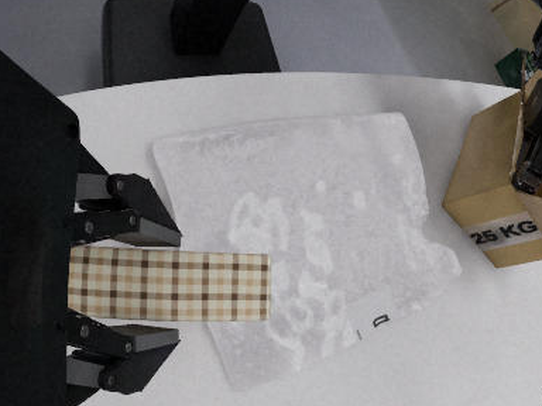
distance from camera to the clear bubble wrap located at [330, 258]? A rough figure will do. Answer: 30 cm
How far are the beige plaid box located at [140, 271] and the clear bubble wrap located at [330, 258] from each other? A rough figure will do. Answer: 19 cm
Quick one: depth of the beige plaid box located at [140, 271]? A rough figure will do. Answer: 15 cm
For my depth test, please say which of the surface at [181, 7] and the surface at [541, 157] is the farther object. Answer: the surface at [181, 7]
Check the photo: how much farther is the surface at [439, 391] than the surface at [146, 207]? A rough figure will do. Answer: 19 cm
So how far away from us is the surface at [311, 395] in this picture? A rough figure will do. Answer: 27 cm
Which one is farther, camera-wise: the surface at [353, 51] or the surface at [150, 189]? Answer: the surface at [353, 51]
